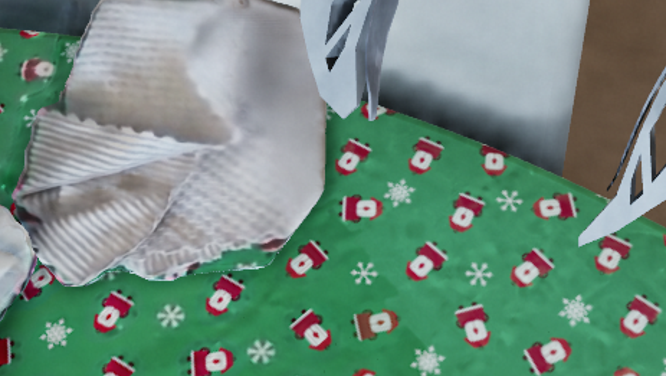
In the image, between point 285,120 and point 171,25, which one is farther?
point 171,25

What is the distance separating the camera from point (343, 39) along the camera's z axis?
0.301 m

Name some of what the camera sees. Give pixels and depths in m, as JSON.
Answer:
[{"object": "beige ribbed garment", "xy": [157, 110], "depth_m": 0.532}]

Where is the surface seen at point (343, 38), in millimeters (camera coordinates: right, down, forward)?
(3, -45, 300)

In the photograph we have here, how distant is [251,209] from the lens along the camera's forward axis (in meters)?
0.501

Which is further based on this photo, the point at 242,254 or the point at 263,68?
the point at 263,68

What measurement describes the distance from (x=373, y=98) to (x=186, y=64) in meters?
0.256

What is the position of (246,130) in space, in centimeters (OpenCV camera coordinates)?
(-4.5, -3.0, 52.1)

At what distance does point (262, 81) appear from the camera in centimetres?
53.4

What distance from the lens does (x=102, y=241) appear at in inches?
19.68

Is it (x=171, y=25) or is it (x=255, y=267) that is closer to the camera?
(x=255, y=267)

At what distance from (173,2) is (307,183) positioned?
140mm

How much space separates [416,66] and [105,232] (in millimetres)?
184

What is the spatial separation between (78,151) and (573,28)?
26.0 cm

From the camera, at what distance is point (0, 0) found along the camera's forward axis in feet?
2.051

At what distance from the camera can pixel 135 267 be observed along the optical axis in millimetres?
494

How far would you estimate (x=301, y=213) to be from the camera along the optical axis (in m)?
0.496

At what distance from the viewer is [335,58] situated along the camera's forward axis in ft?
1.016
